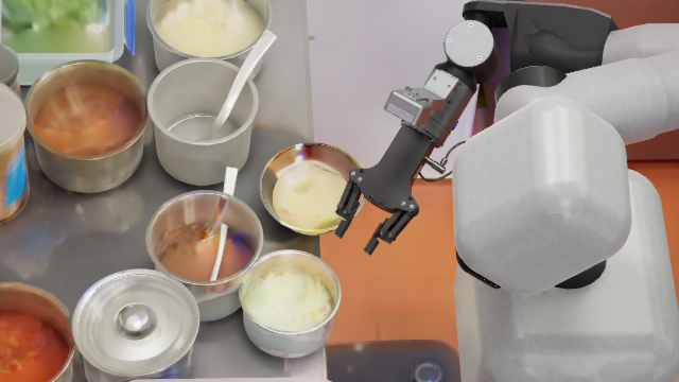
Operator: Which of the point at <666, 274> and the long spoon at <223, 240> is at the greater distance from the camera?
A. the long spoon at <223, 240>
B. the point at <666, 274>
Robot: A
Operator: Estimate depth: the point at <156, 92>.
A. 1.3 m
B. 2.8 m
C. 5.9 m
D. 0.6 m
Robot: B
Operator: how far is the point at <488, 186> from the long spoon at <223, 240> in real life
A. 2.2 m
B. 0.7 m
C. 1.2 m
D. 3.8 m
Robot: B
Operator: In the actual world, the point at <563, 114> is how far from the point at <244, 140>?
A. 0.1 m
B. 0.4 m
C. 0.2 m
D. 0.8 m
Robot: D
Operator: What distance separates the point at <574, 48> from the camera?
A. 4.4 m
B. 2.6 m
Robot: B
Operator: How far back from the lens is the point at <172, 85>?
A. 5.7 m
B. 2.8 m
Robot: B
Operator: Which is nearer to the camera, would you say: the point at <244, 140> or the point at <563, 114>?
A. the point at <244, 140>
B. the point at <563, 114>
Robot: B
